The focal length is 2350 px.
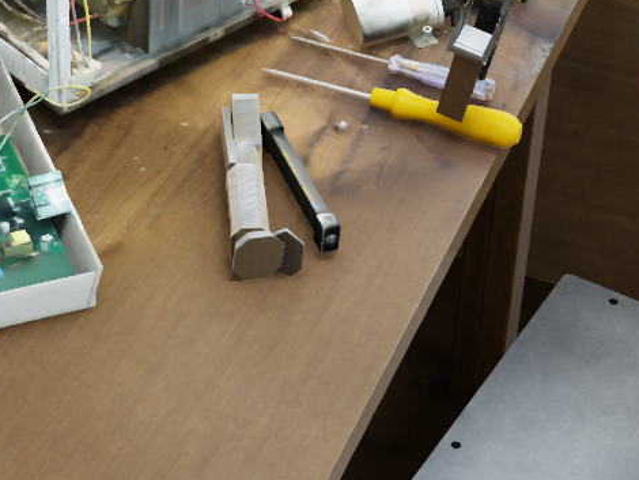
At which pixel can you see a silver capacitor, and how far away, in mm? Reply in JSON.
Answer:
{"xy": [397, 15], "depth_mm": 1913}

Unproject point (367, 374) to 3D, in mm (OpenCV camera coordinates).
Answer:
(34, 94, 1640)

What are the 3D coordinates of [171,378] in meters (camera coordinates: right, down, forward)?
(-0.102, 0.096, 1.629)

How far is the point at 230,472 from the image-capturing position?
1.566m

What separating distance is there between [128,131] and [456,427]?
54.9 cm

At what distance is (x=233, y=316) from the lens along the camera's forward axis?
5.507 ft

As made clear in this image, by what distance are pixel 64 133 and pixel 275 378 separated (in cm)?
31.0

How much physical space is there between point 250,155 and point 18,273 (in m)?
0.209

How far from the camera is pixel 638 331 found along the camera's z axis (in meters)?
2.335

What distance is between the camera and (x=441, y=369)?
107.44 inches

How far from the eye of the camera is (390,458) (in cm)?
262.0

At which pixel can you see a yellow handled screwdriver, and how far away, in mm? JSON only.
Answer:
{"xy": [510, 128], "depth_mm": 1815}

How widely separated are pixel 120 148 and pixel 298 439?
333mm

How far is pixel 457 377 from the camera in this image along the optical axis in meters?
2.650

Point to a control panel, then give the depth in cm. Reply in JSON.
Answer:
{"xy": [10, 241], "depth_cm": 167.8}

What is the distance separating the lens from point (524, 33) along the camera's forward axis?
194.9cm

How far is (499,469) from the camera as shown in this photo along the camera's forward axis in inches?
86.08
